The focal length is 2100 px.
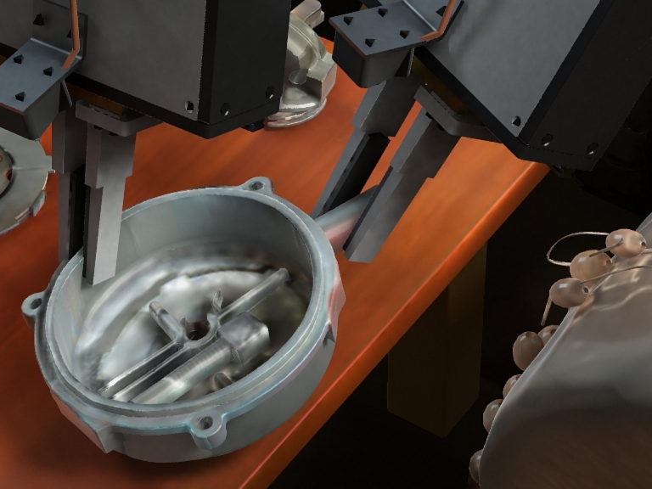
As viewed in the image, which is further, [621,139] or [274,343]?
[621,139]

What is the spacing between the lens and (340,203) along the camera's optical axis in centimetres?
88.0

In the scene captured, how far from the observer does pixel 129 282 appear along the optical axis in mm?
889

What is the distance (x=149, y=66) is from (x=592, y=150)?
17.2 cm

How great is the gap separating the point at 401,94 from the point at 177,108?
0.117 metres

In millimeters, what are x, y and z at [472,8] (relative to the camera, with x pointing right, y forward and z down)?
(56, 807, -91)

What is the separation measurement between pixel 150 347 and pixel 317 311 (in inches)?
3.32

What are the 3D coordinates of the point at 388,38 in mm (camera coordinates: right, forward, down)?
(24, 810, -79)

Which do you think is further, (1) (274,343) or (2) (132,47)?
(1) (274,343)

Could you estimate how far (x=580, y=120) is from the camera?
78.8 centimetres

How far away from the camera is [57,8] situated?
804mm

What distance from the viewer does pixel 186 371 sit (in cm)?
83.4

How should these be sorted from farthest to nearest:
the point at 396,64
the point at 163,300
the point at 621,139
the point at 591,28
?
the point at 621,139 > the point at 163,300 > the point at 396,64 > the point at 591,28

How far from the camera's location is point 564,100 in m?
0.776

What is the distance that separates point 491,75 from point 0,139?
0.926ft

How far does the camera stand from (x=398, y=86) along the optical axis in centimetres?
85.8

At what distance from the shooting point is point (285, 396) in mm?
814
